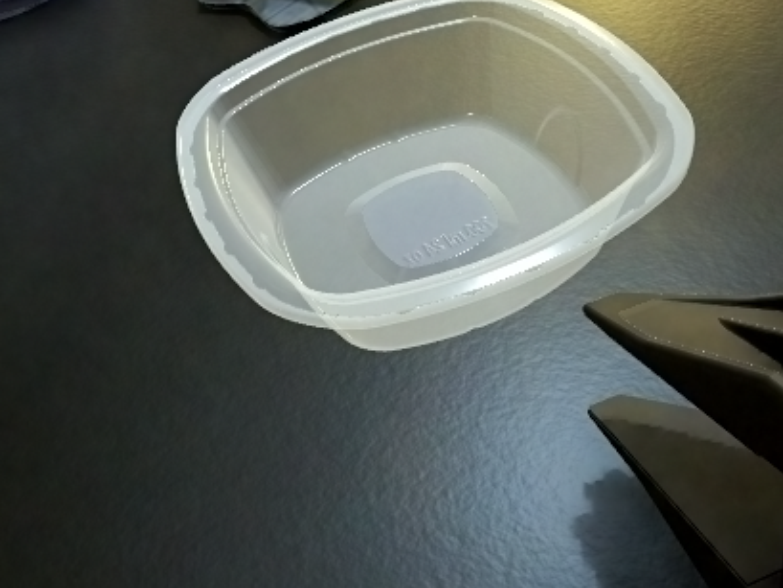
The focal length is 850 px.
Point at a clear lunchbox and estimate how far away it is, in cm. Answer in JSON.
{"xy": [353, 182], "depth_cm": 39.0}
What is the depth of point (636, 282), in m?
0.322
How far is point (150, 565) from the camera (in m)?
0.278
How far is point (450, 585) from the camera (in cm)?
25.6
